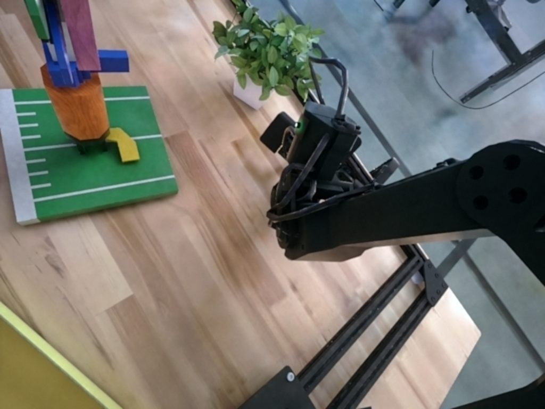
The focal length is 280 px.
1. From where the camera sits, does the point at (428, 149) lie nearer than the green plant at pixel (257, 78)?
no
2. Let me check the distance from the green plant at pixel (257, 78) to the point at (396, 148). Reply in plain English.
Measured in 3D, the distance from the green plant at pixel (257, 78) to the point at (396, 148) is 1.747 m.
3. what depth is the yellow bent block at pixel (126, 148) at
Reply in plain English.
From where the picture was taken, the yellow bent block at pixel (126, 148) is about 0.361 m away.
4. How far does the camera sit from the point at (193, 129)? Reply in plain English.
The camera's distance to the point at (193, 129) comes out to 0.441 m.
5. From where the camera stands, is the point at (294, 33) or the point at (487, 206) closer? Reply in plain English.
Between the point at (294, 33) and the point at (487, 206), the one that comes first in depth is the point at (487, 206).
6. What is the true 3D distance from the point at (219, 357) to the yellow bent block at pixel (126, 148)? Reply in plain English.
Going straight from the point at (219, 357) to the yellow bent block at pixel (126, 148) covers 0.284 m.
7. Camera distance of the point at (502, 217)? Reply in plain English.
Seen from the camera, the point at (502, 217) lies at a depth of 0.117 m.
